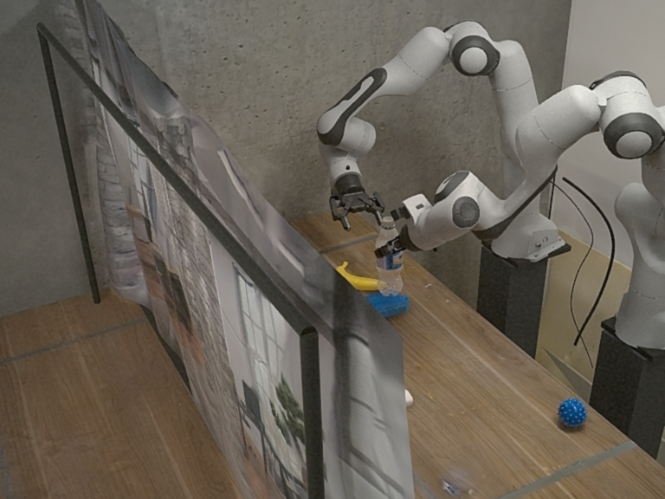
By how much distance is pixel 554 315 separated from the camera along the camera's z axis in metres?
3.166

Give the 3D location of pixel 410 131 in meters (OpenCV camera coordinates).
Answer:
(0.261, -0.393, 2.657)

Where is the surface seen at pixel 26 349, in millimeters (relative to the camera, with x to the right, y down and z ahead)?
(-815, 266, 2126)

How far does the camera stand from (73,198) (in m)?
2.138

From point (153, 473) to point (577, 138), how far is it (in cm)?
114.9

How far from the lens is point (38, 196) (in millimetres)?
2181

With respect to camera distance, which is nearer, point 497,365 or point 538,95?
point 497,365

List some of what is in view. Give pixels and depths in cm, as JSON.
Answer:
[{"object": "water bottle", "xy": [386, 275], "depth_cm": 203.6}, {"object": "blue spiky ball", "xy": [575, 408], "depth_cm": 170.6}]

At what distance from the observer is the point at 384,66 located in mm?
2113

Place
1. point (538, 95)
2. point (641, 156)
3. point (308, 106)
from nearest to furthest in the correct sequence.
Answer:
point (641, 156) < point (308, 106) < point (538, 95)

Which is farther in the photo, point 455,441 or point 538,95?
point 538,95

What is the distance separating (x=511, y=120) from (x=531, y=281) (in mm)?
523

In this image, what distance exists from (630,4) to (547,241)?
82.5cm

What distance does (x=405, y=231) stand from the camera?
189.6 centimetres

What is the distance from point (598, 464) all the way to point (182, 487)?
34.24 inches

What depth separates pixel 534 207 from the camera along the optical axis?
2276 mm

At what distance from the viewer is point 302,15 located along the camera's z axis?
7.551 ft

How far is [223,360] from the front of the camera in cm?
138.0
